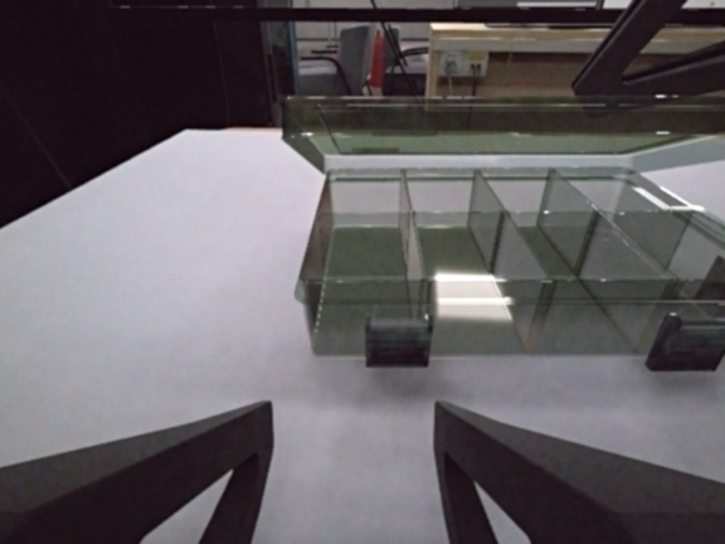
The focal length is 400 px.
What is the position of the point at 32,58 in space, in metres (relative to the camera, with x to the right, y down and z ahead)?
(-0.970, -0.626, 1.193)

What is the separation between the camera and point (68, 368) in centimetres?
17.4

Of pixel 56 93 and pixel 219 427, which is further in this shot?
pixel 56 93

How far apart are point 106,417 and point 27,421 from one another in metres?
0.029

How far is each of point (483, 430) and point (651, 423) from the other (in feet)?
0.391

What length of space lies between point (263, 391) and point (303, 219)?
157mm

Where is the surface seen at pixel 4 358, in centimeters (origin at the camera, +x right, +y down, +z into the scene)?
(-15.8, 3.8, 17.9)

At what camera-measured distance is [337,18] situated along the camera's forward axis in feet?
3.459

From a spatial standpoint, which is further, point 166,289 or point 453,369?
point 166,289

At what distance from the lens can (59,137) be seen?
1.304 m

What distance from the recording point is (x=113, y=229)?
0.282 metres

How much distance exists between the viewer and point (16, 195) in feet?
3.841

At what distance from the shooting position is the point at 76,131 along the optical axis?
1.360m

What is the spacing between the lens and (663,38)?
1355mm

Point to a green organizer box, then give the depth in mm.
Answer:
[485, 273], 223 mm

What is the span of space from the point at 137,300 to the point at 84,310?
2.4 centimetres

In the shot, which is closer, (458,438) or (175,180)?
(458,438)

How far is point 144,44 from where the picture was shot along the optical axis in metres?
1.234
